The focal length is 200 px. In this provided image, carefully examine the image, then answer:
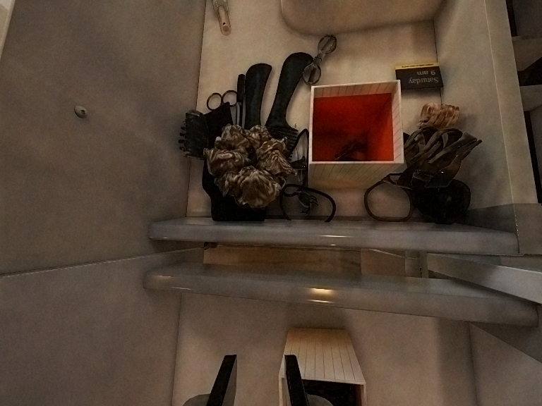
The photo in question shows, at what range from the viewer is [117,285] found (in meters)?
0.175

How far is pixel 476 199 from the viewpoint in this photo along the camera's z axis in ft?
0.624

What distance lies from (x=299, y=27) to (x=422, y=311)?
36.4 cm

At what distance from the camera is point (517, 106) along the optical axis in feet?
0.540

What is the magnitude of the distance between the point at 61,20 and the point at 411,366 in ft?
1.369

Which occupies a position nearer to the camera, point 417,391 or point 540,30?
point 417,391

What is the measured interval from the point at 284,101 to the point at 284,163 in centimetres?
10.8

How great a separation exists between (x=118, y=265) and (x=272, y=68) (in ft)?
0.991

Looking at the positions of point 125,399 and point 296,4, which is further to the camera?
point 296,4

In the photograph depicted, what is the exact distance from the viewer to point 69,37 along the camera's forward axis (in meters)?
0.141

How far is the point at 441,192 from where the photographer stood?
20.9cm

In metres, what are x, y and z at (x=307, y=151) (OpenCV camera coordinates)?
(0.047, -0.066, 0.258)

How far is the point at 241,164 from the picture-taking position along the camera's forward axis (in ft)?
0.669

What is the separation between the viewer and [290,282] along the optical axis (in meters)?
0.178

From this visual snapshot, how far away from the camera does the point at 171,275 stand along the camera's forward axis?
198 mm

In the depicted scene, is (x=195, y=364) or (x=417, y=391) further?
(x=195, y=364)

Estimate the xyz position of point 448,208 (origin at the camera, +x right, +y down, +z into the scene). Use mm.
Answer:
(183, 6, 206)
